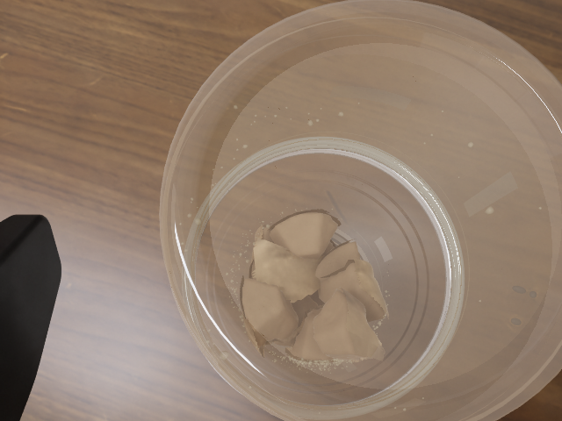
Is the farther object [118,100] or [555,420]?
[118,100]

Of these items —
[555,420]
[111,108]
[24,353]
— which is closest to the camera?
[24,353]

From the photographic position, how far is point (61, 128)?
0.336 m

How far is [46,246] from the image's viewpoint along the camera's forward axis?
74 mm

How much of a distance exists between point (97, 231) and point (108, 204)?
0.016 metres

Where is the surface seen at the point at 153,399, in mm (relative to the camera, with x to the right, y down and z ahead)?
(-69, 102, 308)

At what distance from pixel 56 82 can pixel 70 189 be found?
0.066 metres

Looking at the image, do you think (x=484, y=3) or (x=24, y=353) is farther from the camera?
(x=484, y=3)

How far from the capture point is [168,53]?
1.128 ft

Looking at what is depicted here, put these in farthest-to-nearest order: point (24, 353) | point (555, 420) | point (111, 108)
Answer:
point (111, 108), point (555, 420), point (24, 353)

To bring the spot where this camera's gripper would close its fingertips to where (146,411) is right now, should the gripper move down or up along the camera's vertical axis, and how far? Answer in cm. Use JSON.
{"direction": "down", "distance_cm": 10.3}

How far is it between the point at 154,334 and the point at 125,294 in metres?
0.028

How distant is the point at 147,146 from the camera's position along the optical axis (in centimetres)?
33.4

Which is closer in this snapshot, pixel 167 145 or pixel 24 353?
pixel 24 353

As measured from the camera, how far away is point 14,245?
6.6 cm

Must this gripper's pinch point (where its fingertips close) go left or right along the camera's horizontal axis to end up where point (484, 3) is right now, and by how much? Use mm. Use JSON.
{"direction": "right", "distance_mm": 111}

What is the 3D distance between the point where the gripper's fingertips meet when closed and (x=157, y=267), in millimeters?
258

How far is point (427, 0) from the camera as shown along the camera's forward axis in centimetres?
35.0

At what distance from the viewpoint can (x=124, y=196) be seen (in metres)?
0.328

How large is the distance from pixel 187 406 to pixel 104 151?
0.496ft

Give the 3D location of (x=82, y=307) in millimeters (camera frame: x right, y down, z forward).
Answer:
(-110, 54, 317)

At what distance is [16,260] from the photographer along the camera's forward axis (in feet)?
0.215

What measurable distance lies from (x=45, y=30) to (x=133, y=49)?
2.19 inches

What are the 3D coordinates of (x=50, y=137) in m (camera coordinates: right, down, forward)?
(-0.134, -0.043, 0.335)

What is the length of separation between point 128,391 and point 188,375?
0.033 m

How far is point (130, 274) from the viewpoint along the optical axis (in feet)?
1.051

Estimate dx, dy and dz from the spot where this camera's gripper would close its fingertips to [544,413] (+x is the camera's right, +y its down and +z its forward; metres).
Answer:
(0.128, 0.103, 0.228)
